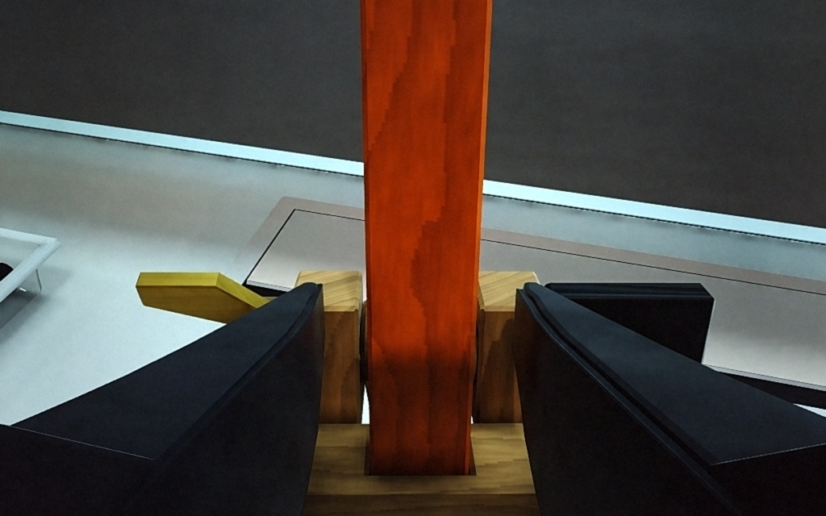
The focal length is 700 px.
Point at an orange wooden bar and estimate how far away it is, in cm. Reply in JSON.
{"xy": [420, 92], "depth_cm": 8.8}
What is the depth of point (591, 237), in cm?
44.6
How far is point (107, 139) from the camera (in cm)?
53.7
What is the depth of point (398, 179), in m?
0.09
